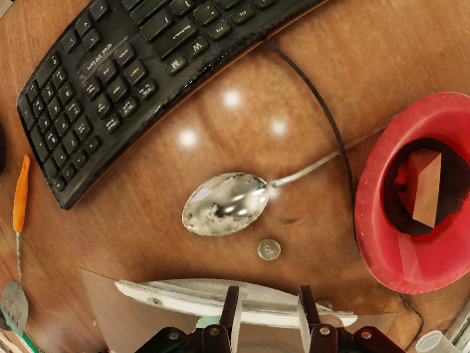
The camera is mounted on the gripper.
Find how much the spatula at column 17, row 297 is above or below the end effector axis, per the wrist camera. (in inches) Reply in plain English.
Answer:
5.1 inches down in the wrist view.
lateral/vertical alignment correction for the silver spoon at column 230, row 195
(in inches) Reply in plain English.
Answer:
Shift 1.1 inches to the left and 2.0 inches up.
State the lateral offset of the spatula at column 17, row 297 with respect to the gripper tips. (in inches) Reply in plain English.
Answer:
Roughly 14.8 inches to the left for the spatula at column 17, row 297.
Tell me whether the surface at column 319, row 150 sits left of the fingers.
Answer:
No
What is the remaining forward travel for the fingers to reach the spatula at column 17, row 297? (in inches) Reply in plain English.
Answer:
Around 2.1 inches forward.
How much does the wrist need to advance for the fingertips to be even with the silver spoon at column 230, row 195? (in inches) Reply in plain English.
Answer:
Something like 2.2 inches.
